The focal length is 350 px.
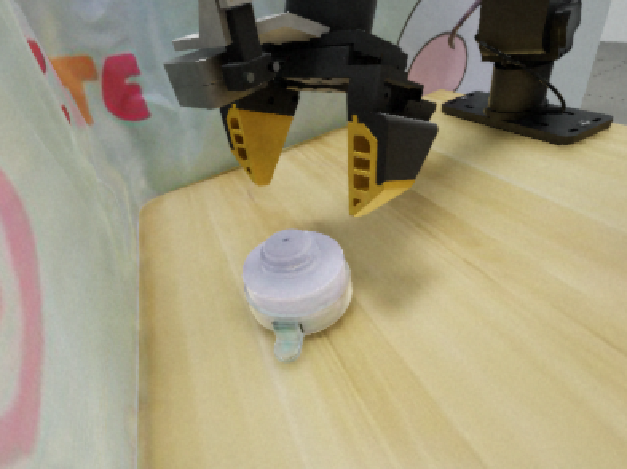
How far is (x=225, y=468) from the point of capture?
196 millimetres

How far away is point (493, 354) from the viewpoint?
23.3 cm

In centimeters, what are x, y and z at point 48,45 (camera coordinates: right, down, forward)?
(-29.0, -20.6, 36.4)

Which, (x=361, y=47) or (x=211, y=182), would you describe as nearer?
(x=361, y=47)

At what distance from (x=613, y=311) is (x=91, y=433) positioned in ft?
1.04

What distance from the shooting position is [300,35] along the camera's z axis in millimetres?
197

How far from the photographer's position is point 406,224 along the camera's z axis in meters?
0.36

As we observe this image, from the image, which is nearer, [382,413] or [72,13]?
[382,413]

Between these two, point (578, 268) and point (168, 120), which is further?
point (168, 120)

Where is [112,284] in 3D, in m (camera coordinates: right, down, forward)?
(-0.159, 0.040, 0.256)

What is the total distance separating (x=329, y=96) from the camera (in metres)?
0.57

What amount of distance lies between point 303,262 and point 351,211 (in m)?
0.05

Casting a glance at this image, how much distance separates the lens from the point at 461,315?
0.26 meters

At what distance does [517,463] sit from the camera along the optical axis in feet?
0.60

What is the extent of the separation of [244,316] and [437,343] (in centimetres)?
15.3

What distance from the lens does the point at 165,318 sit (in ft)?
1.00

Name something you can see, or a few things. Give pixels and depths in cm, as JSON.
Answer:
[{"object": "round lid", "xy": [297, 286], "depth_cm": 24.8}]

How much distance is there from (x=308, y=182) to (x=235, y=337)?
0.25 meters
